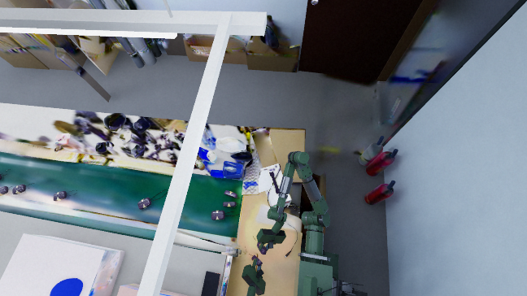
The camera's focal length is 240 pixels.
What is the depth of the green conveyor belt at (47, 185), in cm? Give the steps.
Physical size ≈ 38.4 cm
Endpoints: (45, 202), (52, 159)
Size in the image = sqrt((52 - 45)^2 + (202 - 159)^2) = 44 px
Distance from the camera = focal length * physical size / size in the image = 240 * 38.4 / 44 = 209.5 cm
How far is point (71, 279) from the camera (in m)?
1.052
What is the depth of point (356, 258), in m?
2.244
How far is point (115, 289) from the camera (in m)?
1.181
